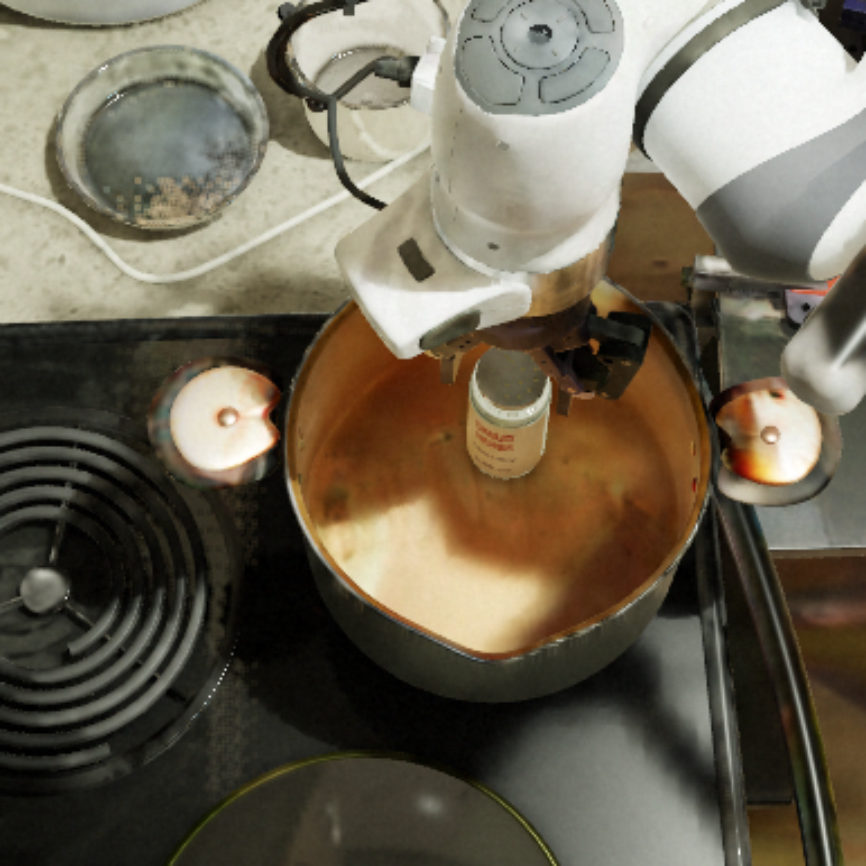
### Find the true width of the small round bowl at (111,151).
14 cm

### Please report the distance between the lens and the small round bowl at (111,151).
137 cm

